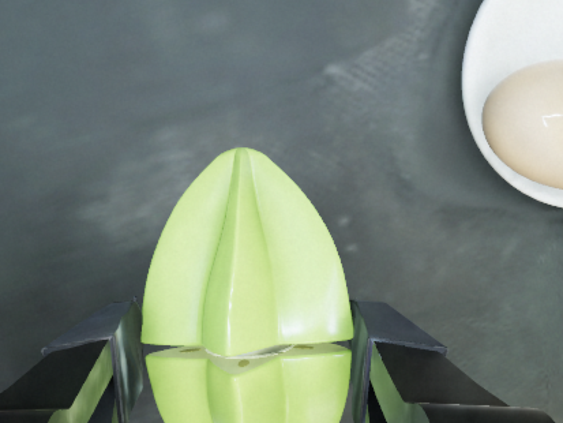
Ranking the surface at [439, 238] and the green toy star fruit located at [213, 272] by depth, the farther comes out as the surface at [439, 238].
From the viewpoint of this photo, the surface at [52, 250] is 29.8 cm away.
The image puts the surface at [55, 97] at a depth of 28.3 cm.
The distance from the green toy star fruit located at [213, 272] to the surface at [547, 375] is 19.5 cm.
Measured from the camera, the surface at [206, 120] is 28.8 cm away.
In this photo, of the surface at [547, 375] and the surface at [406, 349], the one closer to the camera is the surface at [406, 349].
